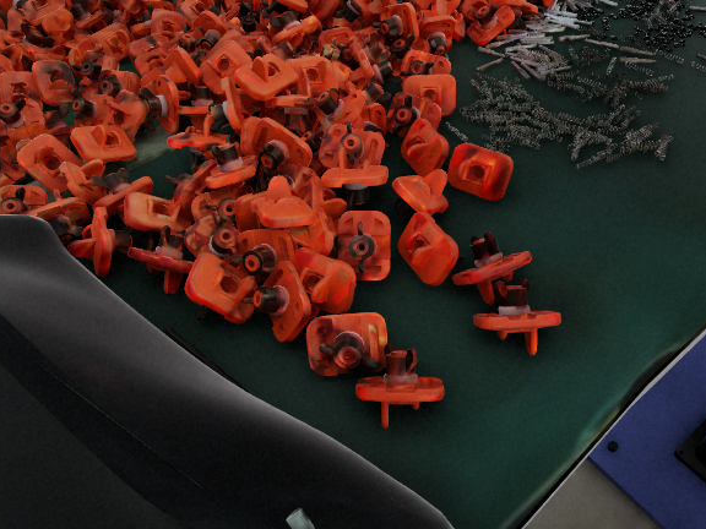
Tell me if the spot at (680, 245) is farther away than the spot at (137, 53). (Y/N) N
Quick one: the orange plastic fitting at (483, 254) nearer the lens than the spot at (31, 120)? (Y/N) Y
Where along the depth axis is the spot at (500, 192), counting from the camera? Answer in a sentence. The spot at (500, 192) is at a depth of 303 mm.
